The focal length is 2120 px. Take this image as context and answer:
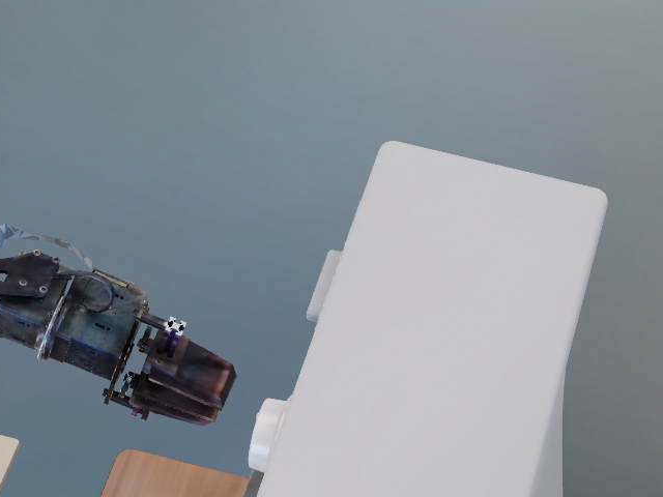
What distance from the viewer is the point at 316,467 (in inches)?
42.62

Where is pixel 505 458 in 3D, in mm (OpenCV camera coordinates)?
(89, 108, 1090)

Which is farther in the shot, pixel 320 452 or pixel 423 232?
pixel 423 232

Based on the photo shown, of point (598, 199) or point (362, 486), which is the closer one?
point (362, 486)

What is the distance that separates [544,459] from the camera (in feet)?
4.290

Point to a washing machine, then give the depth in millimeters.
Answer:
(416,311), 1146 millimeters

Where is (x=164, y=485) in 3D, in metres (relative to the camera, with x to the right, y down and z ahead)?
(-0.128, 0.181, 1.622)

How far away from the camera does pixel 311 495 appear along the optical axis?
1.072 m

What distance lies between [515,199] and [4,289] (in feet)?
0.965

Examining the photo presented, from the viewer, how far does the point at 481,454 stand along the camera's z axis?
1091mm

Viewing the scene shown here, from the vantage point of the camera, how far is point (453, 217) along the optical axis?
1186 millimetres

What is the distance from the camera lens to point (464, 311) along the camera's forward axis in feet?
3.763

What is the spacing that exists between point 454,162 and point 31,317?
10.11 inches

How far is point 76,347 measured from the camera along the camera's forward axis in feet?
3.991

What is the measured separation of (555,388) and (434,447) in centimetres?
7.6

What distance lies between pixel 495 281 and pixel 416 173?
0.086m

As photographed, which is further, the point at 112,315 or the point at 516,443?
the point at 112,315

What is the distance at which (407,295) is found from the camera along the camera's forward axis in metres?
1.152
